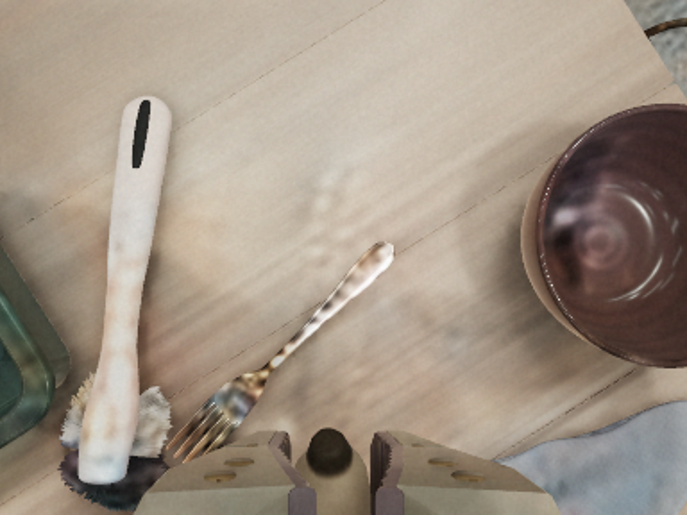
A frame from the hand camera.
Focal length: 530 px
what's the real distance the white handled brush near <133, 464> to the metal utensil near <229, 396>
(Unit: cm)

7.1

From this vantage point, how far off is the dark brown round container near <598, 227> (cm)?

36.1

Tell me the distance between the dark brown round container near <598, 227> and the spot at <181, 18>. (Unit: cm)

31.3

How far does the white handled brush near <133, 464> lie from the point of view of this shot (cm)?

31.9

